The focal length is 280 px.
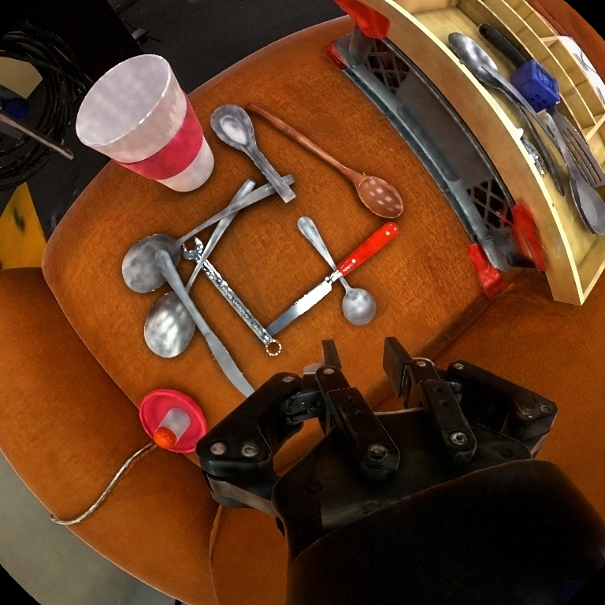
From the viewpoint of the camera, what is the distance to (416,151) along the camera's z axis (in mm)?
300

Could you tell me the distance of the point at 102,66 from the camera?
0.20 metres

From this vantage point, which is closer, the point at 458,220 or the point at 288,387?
the point at 288,387

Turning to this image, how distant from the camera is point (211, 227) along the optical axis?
11.96 inches

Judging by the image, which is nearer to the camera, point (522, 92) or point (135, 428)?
point (522, 92)

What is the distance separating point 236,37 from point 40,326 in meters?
1.11

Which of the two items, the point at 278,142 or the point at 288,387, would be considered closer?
the point at 288,387

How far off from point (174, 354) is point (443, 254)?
35.7cm

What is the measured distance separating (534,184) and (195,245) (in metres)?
0.36

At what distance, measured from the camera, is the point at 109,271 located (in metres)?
0.30

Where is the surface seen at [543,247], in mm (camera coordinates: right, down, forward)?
(244, -55, 199)

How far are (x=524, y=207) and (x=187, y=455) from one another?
0.52 m

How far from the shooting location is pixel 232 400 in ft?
1.07

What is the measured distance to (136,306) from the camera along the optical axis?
0.31 metres

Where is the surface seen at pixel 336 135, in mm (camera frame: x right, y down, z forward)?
(42, -204, 294)

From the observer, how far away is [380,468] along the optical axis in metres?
0.06

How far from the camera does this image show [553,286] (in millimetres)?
211
